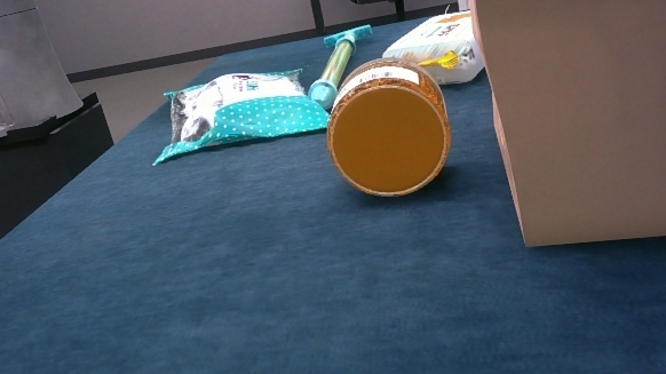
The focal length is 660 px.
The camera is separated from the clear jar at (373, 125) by 42.3 cm.
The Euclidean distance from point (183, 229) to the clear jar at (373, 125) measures 15.3 cm.
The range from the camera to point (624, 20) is 29.8 cm.
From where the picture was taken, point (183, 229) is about 46.3 cm away.
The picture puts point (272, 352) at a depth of 30.5 cm.
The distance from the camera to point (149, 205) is 52.3 cm.
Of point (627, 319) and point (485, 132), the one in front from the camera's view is point (627, 319).
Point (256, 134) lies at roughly 62.3 cm from the camera.
